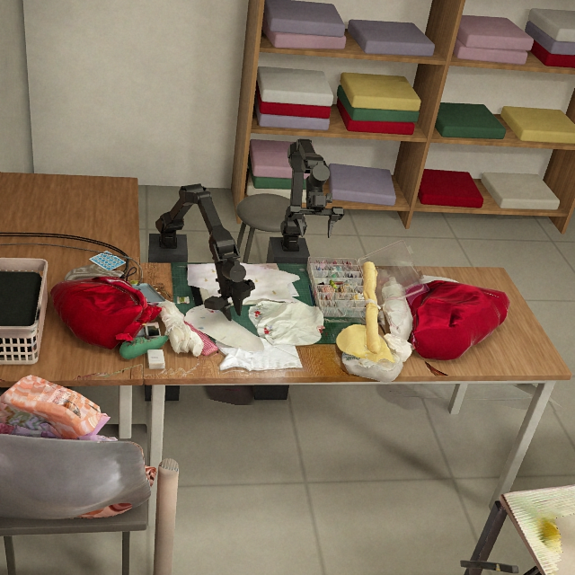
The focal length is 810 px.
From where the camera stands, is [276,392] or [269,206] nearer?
[276,392]

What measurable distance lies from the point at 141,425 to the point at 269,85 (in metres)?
2.23

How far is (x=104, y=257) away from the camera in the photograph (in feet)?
9.45

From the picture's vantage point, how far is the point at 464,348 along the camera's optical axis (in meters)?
2.59

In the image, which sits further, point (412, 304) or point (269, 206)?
point (269, 206)

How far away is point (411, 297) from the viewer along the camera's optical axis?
2756 millimetres

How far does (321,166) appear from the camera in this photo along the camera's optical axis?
2.61 m

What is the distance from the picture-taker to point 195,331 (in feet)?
8.50

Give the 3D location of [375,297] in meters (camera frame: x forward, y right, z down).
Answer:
(2.761, 0.301, 0.035)

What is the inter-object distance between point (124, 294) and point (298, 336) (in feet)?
1.89

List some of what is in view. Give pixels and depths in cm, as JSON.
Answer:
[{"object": "whitish bag", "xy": [378, 371], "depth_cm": 250.1}]

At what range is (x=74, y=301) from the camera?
246.0cm

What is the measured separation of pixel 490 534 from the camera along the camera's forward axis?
6.805ft

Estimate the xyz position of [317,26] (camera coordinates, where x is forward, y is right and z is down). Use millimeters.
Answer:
(4018, 149, -1294)

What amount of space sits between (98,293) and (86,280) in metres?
0.12

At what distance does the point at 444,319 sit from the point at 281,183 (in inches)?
83.12

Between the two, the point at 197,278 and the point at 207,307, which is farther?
the point at 197,278

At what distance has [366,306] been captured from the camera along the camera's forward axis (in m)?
2.73
